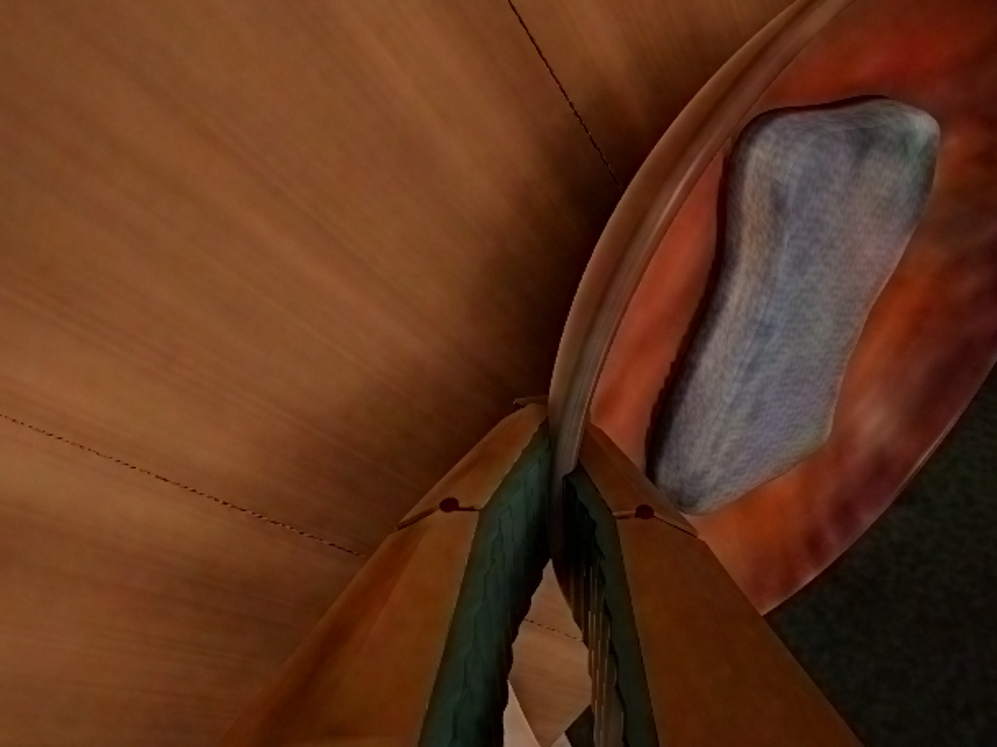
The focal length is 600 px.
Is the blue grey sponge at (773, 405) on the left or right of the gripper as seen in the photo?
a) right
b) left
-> a
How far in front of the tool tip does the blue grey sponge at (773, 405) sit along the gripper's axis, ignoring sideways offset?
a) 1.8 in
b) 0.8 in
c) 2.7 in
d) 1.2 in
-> d
